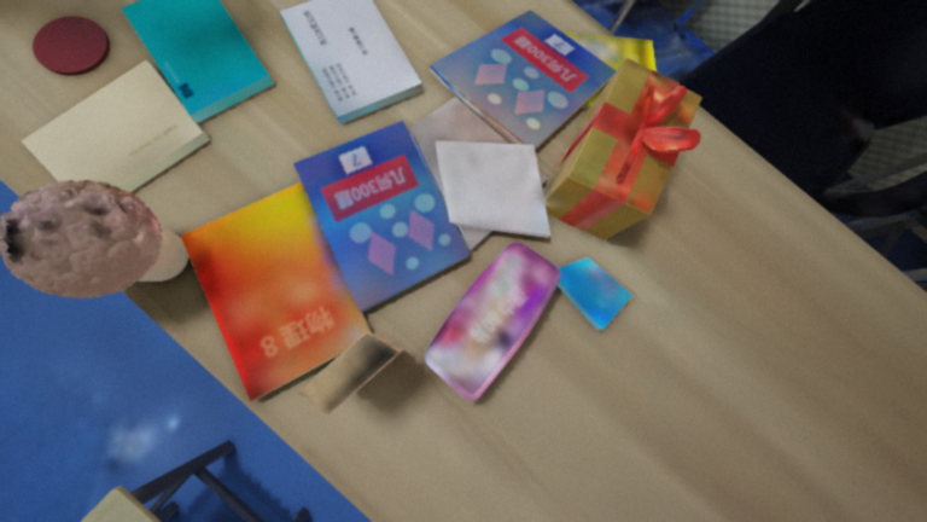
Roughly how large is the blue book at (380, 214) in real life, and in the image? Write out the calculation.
Real size ≈ 22.6 cm
Opposite edges: (344, 142), (415, 283)
Apparent size = sqrt((415 - 344)^2 + (283 - 142)^2) = 158 px
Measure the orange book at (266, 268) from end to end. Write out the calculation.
Real size ≈ 23.2 cm
Opposite edges: (240, 209), (312, 369)
Apparent size = sqrt((312 - 240)^2 + (369 - 209)^2) = 175 px
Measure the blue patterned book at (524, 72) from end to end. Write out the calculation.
Real size ≈ 19.4 cm
Opposite edges: (480, 36), (573, 114)
Apparent size = sqrt((573 - 480)^2 + (114 - 36)^2) = 121 px
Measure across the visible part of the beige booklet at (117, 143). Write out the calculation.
Real size ≈ 13.8 cm
Opposite edges: (87, 97), (143, 183)
Apparent size = sqrt((143 - 87)^2 + (183 - 97)^2) = 103 px
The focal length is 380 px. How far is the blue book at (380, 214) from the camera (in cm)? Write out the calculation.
Depth = focal length * real size / apparent size = 380 * 22.6 / 158 = 54.4 cm
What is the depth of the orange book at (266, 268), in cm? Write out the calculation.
Depth = focal length * real size / apparent size = 380 * 23.2 / 175 = 50.4 cm
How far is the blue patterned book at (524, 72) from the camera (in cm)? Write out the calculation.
Depth = focal length * real size / apparent size = 380 * 19.4 / 121 = 60.9 cm
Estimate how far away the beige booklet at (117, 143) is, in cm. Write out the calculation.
Depth = focal length * real size / apparent size = 380 * 13.8 / 103 = 50.9 cm
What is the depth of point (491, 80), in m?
0.597
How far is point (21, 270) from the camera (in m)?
0.340
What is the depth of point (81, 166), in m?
0.494
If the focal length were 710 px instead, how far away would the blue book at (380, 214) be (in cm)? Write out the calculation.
Depth = focal length * real size / apparent size = 710 * 22.6 / 158 = 101.6 cm
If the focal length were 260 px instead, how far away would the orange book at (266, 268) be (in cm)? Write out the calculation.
Depth = focal length * real size / apparent size = 260 * 23.2 / 175 = 34.5 cm
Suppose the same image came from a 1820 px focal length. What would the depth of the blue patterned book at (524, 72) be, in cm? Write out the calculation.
Depth = focal length * real size / apparent size = 1820 * 19.4 / 121 = 291.8 cm
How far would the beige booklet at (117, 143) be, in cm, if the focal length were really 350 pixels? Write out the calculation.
Depth = focal length * real size / apparent size = 350 * 13.8 / 103 = 46.9 cm
